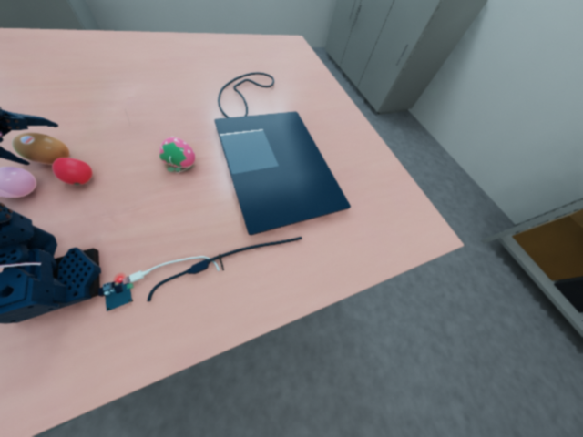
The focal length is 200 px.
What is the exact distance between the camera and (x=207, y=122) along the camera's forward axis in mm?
539

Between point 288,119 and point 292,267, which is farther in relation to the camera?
point 288,119

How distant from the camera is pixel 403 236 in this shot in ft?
1.516

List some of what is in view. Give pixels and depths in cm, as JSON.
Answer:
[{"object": "black laptop", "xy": [273, 168], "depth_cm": 47.4}, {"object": "circuit board", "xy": [121, 289], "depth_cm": 32.0}, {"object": "light pink peach", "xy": [12, 178], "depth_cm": 33.8}, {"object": "red tomato", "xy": [60, 167], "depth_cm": 36.4}, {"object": "black cable adapter", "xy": [204, 267], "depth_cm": 35.3}, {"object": "pink strawberry", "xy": [180, 152], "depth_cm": 41.8}]

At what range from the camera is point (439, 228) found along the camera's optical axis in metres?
0.488

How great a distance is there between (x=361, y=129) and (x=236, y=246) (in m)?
0.518

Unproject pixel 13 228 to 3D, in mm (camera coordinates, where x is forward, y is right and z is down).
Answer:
(248, -342, 12)

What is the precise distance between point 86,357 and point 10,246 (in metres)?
0.177

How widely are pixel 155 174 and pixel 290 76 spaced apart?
1.848 feet

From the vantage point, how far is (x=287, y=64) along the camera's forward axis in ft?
2.451

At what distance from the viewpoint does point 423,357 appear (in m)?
1.035

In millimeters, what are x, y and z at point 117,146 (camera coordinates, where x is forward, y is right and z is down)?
(460, -394, -165)

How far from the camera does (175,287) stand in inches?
13.45

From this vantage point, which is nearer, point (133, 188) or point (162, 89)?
point (133, 188)

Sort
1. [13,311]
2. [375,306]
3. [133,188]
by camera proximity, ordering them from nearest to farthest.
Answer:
[13,311], [133,188], [375,306]

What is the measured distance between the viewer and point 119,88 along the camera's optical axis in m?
0.549

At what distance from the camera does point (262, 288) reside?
1.189 feet

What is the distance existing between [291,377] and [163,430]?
51.6 centimetres
